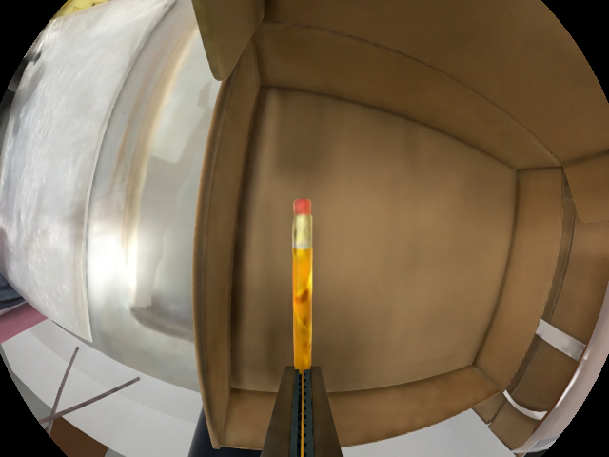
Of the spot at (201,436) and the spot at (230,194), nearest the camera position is the spot at (230,194).
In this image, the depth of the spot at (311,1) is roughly 7.7 cm.
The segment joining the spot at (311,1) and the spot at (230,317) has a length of 24.3 cm.
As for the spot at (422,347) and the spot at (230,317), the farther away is the spot at (422,347).
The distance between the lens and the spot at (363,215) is 19.7 cm.
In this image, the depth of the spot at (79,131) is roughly 14.7 cm.
